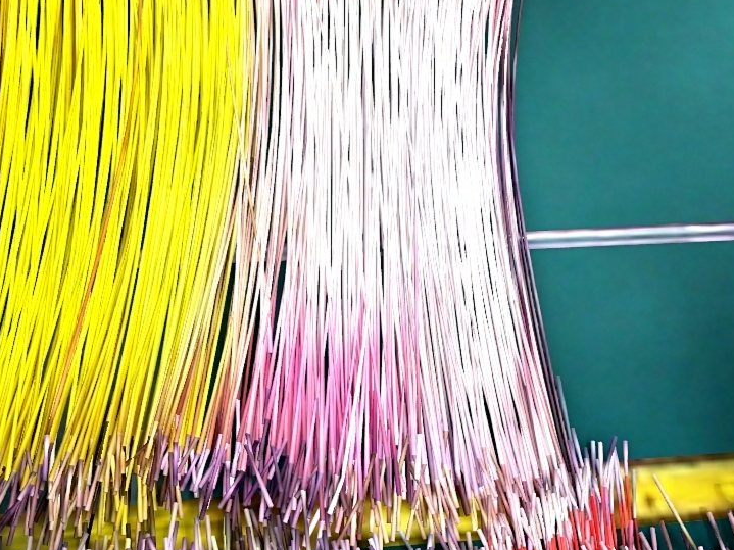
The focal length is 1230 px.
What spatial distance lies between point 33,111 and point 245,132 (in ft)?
0.225

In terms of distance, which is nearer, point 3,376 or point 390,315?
point 3,376

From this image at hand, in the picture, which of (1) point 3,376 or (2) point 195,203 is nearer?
(1) point 3,376

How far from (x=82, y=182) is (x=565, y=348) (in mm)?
159

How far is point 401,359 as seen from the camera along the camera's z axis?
36.9 centimetres

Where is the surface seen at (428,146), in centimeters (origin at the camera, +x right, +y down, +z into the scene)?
(2.0, -4.3, 40.7)

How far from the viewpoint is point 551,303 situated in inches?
15.47

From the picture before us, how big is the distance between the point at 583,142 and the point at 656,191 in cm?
3.0

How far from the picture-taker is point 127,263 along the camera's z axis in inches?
14.41

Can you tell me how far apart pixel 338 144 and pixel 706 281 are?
12.8 cm

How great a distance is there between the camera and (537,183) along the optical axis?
0.412 metres

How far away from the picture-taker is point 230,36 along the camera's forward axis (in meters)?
0.409

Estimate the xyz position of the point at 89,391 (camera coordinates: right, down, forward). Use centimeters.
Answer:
(-7.9, 3.3, 34.6)

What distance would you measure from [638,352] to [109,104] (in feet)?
0.608

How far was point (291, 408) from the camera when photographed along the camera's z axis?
1.172ft

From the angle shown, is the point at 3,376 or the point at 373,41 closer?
the point at 3,376

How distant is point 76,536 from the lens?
13.12 inches

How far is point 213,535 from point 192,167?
0.115 m

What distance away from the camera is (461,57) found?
42.4cm

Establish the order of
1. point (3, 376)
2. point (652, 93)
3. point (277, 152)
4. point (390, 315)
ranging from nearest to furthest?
point (3, 376), point (390, 315), point (277, 152), point (652, 93)

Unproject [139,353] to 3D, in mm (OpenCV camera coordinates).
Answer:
(-66, 23, 353)

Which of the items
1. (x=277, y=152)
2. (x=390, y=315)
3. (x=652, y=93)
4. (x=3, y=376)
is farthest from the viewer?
(x=652, y=93)

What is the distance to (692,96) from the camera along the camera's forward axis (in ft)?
1.439
